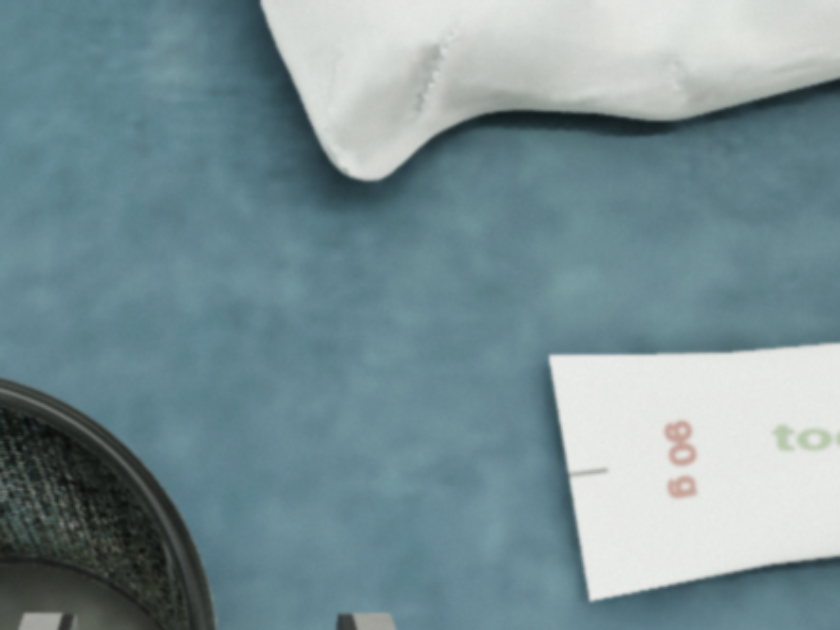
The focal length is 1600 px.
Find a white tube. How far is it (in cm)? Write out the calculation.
Position in the image: (784, 447)
Opposite edges: (738, 352), (749, 567)
Size in the image = √((749 − 738)² + (567 − 352)²) = 215 px
True size ≈ 4.7 cm
Distance = focal length × true size ÷ size in the image = 1600 × 4.7 ÷ 215 = 35.0 cm
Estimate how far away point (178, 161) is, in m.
0.365
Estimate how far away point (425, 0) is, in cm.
34.5
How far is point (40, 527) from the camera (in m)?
0.310
